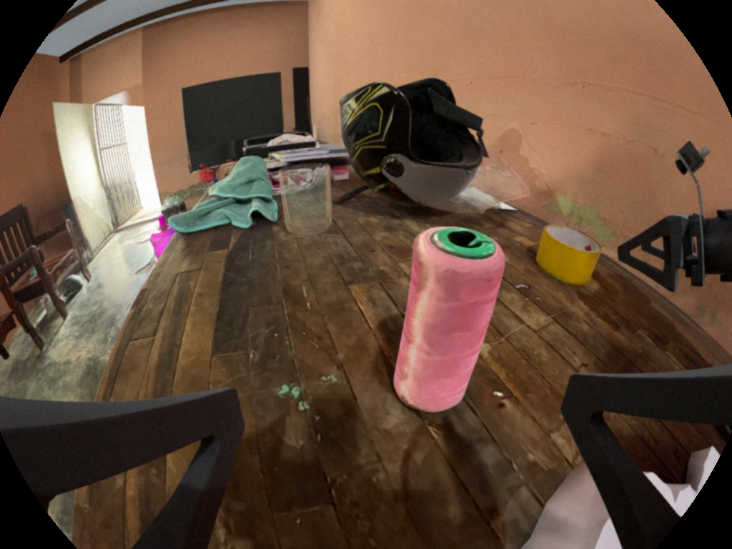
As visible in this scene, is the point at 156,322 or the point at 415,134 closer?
the point at 156,322

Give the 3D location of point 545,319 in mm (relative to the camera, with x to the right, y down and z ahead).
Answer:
(183, 46, 236)

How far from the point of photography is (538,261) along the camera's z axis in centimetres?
32.6

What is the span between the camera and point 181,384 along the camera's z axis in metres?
0.175

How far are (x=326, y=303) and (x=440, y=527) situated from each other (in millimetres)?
215

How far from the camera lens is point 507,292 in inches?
10.96

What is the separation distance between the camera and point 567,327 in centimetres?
22.3

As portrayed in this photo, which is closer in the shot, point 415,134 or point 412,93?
point 412,93

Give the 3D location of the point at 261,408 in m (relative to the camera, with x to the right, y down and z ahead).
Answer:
(-0.073, 0.093, 0.166)

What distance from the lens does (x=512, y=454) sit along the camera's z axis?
13.0 cm

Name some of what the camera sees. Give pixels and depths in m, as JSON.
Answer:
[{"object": "grey book", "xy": [338, 149], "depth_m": 0.649}, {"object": "pink thread spool", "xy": [440, 302], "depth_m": 0.118}, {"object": "teal towel", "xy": [232, 196], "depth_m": 0.491}, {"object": "yellow tape roll", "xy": [577, 254], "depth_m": 0.266}, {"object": "black helmet", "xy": [434, 159], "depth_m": 0.533}, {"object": "clear cup", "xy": [302, 184], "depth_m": 0.363}]

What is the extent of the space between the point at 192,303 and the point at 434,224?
1.236 feet

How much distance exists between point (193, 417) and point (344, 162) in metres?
0.742

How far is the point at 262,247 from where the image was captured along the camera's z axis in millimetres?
379

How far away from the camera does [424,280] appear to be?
0.399 ft

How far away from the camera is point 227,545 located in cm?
8.2

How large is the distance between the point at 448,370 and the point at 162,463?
195mm
